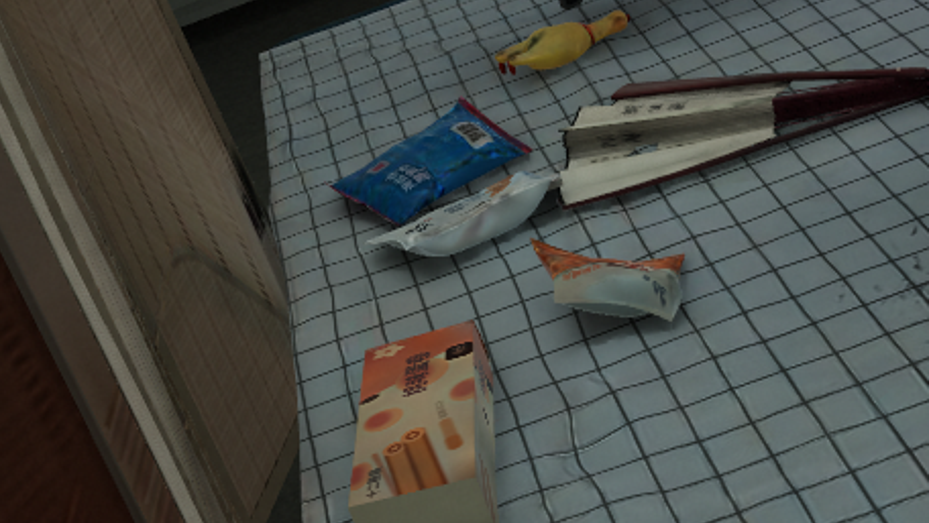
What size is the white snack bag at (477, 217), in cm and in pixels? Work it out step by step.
Actual size ≈ 14.6 cm
Edges: (406, 250), (562, 179)
Size in the image = √((562 - 406)² + (250 - 179)²) = 171 px
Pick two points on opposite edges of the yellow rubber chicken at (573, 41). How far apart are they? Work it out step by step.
Actual size ≈ 13.8 cm
Edges: (497, 59), (623, 30)
Size in the image = √((623 - 497)² + (59 - 30)²) = 129 px
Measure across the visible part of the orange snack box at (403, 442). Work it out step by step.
Actual size ≈ 9.9 cm
Edges: (354, 445), (494, 439)
Size in the image = √((494 - 354)² + (445 - 439)²) = 140 px
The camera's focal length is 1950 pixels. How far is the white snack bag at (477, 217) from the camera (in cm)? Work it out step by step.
Depth = focal length · actual size / size in the image = 1950 · 14.6 / 171 = 166.5 cm
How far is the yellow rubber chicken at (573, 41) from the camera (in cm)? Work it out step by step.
Depth = focal length · actual size / size in the image = 1950 · 13.8 / 129 = 208.6 cm
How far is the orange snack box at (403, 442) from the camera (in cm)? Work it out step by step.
Depth = focal length · actual size / size in the image = 1950 · 9.9 / 140 = 137.9 cm
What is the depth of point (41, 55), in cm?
243.3
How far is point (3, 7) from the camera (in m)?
2.355
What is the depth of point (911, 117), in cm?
160.9
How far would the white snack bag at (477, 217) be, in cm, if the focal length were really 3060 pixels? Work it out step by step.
Depth = focal length · actual size / size in the image = 3060 · 14.6 / 171 = 261.3 cm
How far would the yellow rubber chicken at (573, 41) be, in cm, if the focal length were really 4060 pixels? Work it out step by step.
Depth = focal length · actual size / size in the image = 4060 · 13.8 / 129 = 434.3 cm
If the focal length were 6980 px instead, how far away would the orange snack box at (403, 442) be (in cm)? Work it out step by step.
Depth = focal length · actual size / size in the image = 6980 · 9.9 / 140 = 493.6 cm
